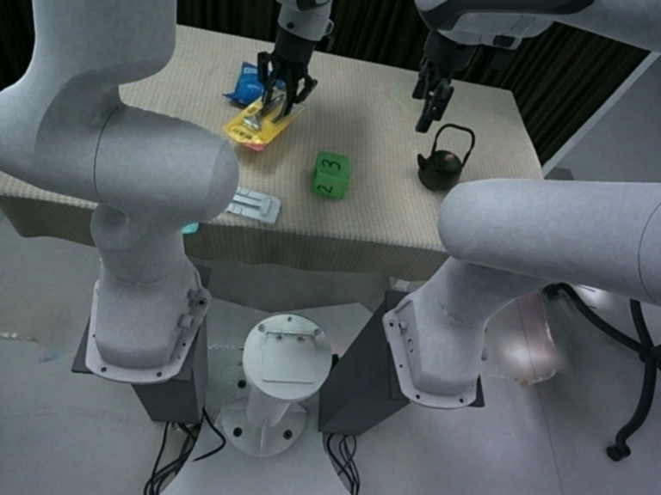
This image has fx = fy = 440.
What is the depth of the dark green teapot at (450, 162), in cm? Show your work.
Real span ~ 6.5 cm
Endpoints: (434, 155), (460, 167)
Span in pixels = sqrt((460 - 434)**2 + (167 - 155)**2) = 29 px
Depth = focal length * real span / span in pixels = 440 * 6.5 / 29 = 98.6 cm
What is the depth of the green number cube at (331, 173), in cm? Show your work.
Real span ~ 9.1 cm
Endpoints: (326, 195), (336, 153)
Span in pixels = sqrt((336 - 326)**2 + (195 - 153)**2) = 43 px
Depth = focal length * real span / span in pixels = 440 * 9.1 / 43 = 93.1 cm
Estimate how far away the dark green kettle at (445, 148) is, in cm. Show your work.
Real span ~ 15.3 cm
Endpoints: (428, 189), (456, 125)
Span in pixels = sqrt((456 - 428)**2 + (189 - 125)**2) = 70 px
Depth = focal length * real span / span in pixels = 440 * 15.3 / 70 = 96.2 cm
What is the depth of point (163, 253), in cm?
56.8
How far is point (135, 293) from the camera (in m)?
0.62
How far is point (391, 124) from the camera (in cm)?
112.6
